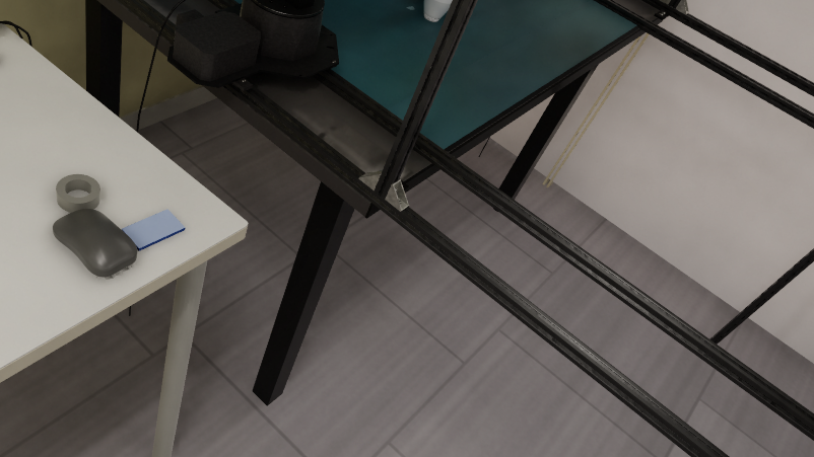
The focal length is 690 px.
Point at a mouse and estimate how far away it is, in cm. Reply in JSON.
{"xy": [80, 226], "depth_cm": 79.1}
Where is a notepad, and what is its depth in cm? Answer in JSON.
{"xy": [149, 236], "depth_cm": 84.0}
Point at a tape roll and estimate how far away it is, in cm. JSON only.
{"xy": [65, 199], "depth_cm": 83.1}
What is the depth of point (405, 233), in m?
2.019
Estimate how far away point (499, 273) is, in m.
1.999
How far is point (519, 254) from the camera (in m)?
2.073
